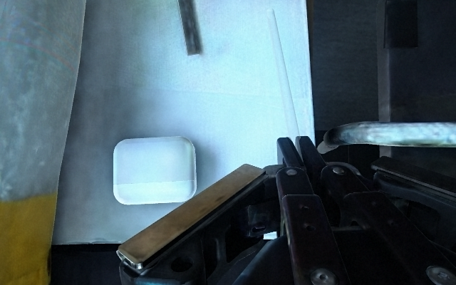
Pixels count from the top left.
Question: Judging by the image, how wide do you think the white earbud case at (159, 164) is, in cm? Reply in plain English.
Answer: The width across the white earbud case at (159, 164) works out to 5.3 cm.

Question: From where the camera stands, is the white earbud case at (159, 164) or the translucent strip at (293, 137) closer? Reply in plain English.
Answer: Measured from the camera, the closer of the white earbud case at (159, 164) and the translucent strip at (293, 137) is the translucent strip.

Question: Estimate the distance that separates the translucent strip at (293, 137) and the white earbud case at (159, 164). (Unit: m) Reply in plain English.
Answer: The estimated distance from the white earbud case at (159, 164) to the translucent strip at (293, 137) is 0.092 m.

